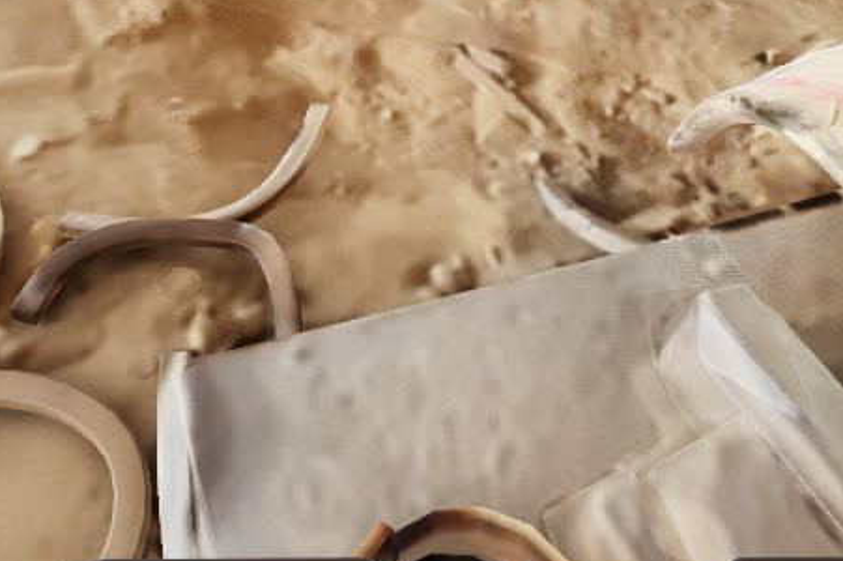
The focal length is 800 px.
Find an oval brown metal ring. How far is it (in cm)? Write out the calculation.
Location: (415, 543)
Endpoints: (364, 540), (547, 540)
Apparent size = 547 - 364 = 183 px
Physical size: about 3.7 cm
Depth = focal length * physical size / apparent size = 800 * 3.7 / 183 = 16.2 cm
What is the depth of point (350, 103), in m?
0.394
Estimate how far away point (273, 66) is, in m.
0.391
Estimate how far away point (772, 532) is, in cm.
18.1
